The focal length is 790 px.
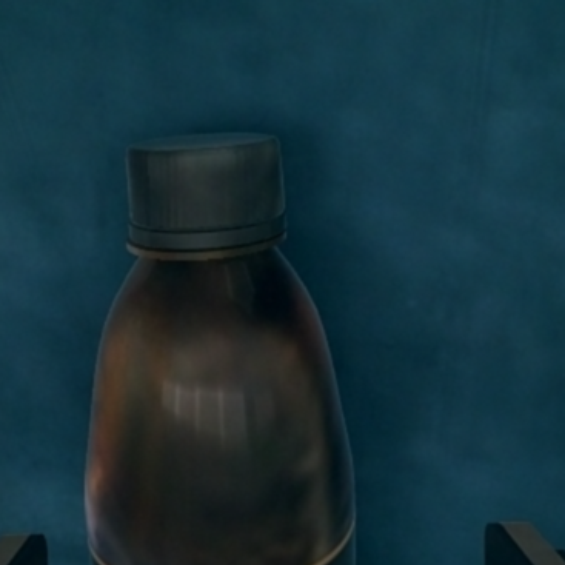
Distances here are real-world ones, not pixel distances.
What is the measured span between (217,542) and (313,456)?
0.024 m

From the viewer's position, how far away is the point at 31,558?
13.1 centimetres

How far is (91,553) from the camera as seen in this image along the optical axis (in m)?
0.163

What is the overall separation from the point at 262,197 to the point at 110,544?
0.073m

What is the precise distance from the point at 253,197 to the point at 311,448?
4.9 centimetres

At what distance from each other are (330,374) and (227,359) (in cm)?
2.7

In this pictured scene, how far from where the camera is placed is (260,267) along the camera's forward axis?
150 mm

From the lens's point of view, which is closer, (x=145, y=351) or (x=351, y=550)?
(x=145, y=351)

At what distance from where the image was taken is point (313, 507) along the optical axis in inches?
5.98

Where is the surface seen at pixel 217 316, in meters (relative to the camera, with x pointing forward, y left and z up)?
(0.144, 0.012, -0.006)

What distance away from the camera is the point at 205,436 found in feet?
0.468

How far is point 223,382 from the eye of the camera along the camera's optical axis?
14.2 centimetres

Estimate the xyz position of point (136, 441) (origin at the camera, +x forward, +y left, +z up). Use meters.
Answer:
(0.146, 0.027, -0.029)

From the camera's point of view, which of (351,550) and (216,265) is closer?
(216,265)

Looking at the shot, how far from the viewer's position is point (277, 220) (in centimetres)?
15.1

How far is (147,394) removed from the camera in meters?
0.144
